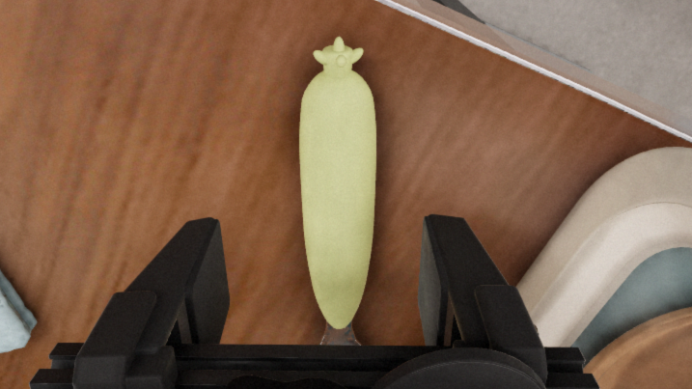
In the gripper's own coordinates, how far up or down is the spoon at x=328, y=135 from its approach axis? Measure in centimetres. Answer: Move the gripper 2.4 centimetres up.
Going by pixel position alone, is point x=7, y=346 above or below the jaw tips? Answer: Point x=7, y=346 appears below the jaw tips in the camera image.
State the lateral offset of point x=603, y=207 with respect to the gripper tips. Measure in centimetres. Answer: About 8.3 centimetres to the right, I think.
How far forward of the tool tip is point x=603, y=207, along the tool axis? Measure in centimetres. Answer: 2.5 centimetres from the fingertips.
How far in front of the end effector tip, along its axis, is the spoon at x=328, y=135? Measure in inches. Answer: About 0.8 inches, forward only.
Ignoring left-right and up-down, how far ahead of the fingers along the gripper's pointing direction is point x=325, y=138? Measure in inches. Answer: 0.8 inches forward.
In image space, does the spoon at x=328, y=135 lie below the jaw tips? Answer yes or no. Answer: No.
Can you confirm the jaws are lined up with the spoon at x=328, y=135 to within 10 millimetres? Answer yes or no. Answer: No
